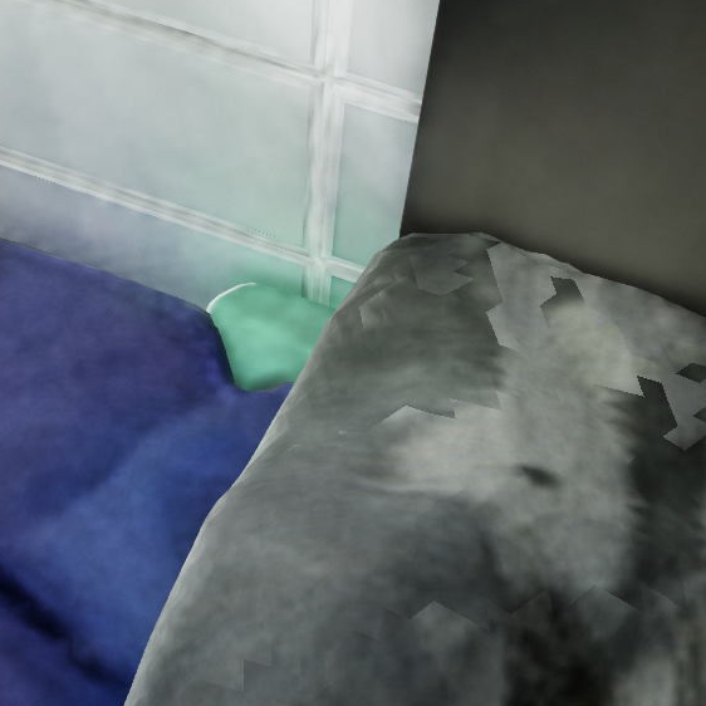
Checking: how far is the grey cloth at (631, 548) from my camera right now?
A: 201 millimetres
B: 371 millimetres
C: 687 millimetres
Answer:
A
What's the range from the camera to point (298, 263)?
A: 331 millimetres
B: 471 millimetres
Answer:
A
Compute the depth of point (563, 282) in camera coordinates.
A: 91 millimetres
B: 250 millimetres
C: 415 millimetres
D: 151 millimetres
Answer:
B
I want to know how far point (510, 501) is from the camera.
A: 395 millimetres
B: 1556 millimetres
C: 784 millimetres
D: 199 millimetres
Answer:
D
